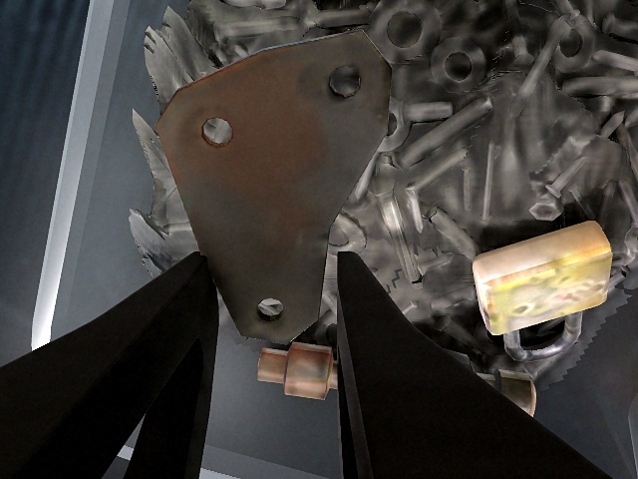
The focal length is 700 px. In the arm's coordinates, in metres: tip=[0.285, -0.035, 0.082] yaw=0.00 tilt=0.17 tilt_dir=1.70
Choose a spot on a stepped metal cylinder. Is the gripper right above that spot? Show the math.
Stepped metal cylinder: at (307, 370)
Spot straight below the gripper: (298, 176)
Offset right in the picture ≈ 0.001 m
Offset up in the picture ≈ -0.058 m
Picture right, in the arm's axes = (cos(yaw), sin(yaw)) = (cos(0.00), sin(0.00)) = (1.000, 0.000)
Picture up, in the arm's axes = (-sin(yaw), cos(yaw)) = (0.000, 1.000)
Move = offset right × picture right + offset up × picture up = 0.001 × (1.000, 0.000) + (-0.058) × (0.000, 1.000) = (0.001, -0.058) m
Target = tip + move = (0.285, -0.035) + (0.001, -0.058) = (0.286, -0.093) m
Length of the move = √(0.001² + (-0.058)²) = 0.058 m
Lined up (within 0.02 m)? 0.058 ≥ 0.02, so no
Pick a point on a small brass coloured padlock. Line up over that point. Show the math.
Small brass coloured padlock: at (543, 274)
Spot straight below the gripper: (298, 176)
Offset right in the picture ≈ 0.056 m
Offset up in the picture ≈ -0.020 m
Picture right, in the arm's axes = (cos(yaw), sin(yaw)) = (cos(0.00), sin(0.00)) = (1.000, 0.000)
Picture up, in the arm's axes = (-sin(yaw), cos(yaw)) = (0.000, 1.000)
Move = offset right × picture right + offset up × picture up = 0.056 × (1.000, 0.000) + (-0.020) × (0.000, 1.000) = (0.056, -0.020) m
Target = tip + move = (0.285, -0.035) + (0.056, -0.020) = (0.341, -0.055) m
Length of the move = √(0.056² + (-0.020)²) = 0.059 m
Lined up to begin with (within 0.02 m)? 0.059 ≥ 0.02, so no
